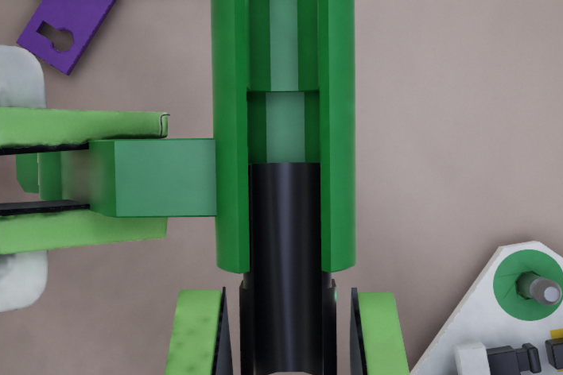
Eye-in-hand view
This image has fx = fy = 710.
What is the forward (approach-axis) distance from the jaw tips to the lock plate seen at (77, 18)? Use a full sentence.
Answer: For the fingertips to be even with the lock plate seen at (77, 18), the arm must advance 9.3 in.
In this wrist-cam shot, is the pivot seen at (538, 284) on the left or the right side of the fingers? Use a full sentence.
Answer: To grasp the pivot seen at (538, 284), the jaws have to slide right.
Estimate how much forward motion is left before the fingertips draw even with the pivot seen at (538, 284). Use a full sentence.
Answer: The fingertips would draw level with the pivot seen at (538, 284) after a forward move of 4.6 in.
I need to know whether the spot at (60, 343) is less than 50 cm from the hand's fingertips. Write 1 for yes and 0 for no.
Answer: 1
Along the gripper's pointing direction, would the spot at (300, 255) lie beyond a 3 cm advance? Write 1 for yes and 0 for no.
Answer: 0
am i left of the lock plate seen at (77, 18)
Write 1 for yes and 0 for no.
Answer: 0
